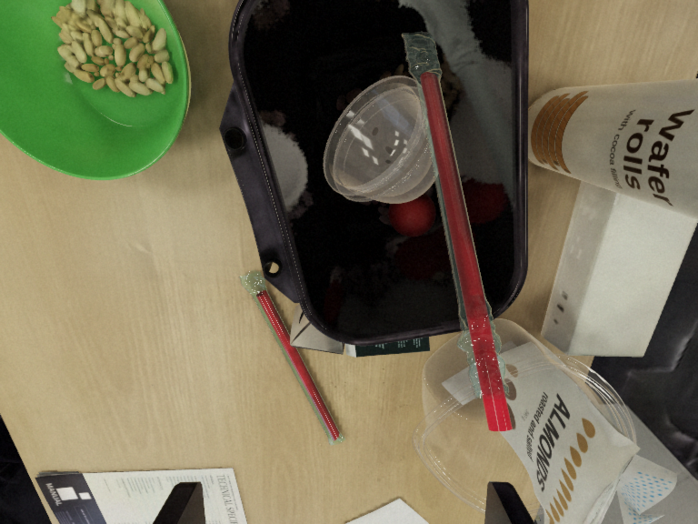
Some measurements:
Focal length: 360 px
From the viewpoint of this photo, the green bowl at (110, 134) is 31 centimetres away.
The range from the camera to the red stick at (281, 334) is 40 centimetres.
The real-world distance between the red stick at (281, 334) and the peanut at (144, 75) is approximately 27 centimetres.
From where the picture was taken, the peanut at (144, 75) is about 30 centimetres away.
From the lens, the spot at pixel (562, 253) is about 37 centimetres away.
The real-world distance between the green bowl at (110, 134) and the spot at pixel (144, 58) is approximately 7 centimetres.
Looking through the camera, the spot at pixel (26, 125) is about 28 centimetres away.
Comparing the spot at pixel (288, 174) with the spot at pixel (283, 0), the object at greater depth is the spot at pixel (288, 174).
